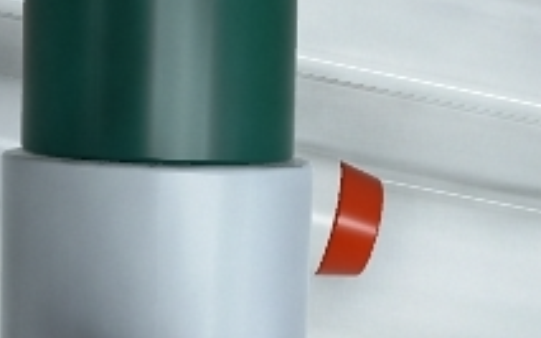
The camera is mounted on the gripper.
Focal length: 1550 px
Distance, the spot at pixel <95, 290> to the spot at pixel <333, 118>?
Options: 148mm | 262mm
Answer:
148mm
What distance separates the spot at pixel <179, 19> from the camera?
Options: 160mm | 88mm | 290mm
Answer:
88mm
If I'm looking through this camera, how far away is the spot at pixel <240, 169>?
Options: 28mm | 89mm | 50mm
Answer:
89mm
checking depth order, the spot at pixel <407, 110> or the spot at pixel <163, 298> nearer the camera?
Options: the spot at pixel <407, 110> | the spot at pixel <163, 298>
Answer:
the spot at pixel <163, 298>
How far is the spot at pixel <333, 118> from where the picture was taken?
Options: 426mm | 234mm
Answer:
234mm
